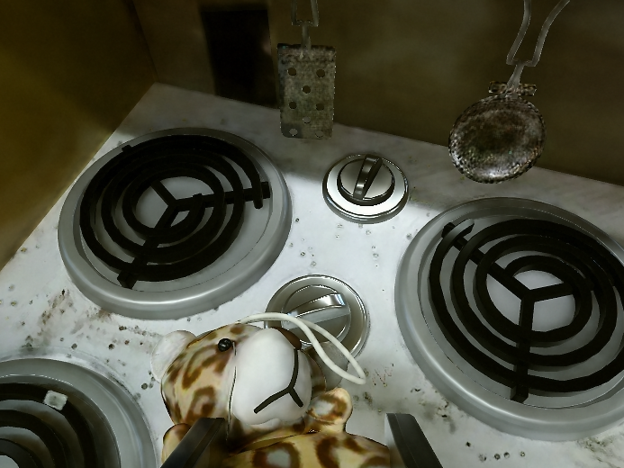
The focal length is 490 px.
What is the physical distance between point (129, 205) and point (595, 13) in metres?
0.26

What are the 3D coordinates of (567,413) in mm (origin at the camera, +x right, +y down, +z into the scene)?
(114, 80, 215)

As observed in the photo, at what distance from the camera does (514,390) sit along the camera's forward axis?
22.0cm

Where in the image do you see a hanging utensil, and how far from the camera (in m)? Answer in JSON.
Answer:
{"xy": [508, 123], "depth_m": 0.228}

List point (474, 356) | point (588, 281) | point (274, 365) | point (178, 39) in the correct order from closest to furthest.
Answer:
1. point (274, 365)
2. point (474, 356)
3. point (588, 281)
4. point (178, 39)

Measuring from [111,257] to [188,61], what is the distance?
0.512ft

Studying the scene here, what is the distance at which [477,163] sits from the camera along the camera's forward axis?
0.24 metres

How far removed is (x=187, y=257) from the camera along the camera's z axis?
0.897ft

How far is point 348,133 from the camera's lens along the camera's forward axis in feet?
1.09

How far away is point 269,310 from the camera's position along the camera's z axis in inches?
9.96

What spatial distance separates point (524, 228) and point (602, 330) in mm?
65

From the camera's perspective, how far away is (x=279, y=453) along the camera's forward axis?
101mm

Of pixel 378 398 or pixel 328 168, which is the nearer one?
pixel 378 398

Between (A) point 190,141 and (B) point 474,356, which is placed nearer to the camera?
(B) point 474,356

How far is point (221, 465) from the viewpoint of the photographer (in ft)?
0.33

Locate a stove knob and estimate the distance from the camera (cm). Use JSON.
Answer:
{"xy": [367, 187], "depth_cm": 28.7}

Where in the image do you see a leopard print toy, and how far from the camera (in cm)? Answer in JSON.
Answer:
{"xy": [296, 445], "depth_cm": 10.3}

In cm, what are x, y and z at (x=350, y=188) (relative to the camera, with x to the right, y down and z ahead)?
(2.3, -2.7, 29.0)

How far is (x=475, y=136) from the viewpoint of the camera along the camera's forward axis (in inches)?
9.23
